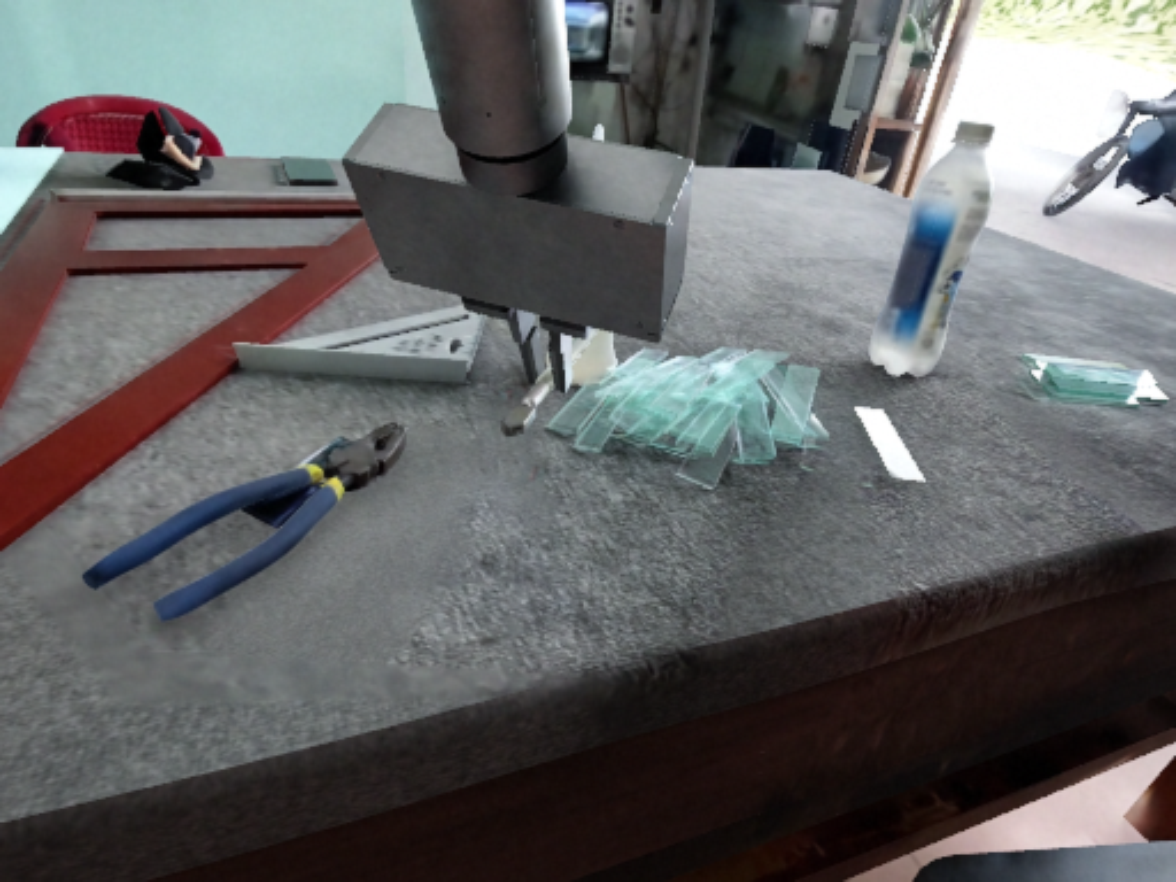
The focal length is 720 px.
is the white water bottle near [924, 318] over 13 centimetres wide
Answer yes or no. No
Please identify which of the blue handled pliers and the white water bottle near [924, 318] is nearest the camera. The blue handled pliers
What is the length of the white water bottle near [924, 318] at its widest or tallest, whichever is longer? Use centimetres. Approximately 19.6 centimetres
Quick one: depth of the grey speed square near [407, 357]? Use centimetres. Approximately 56.0 centimetres
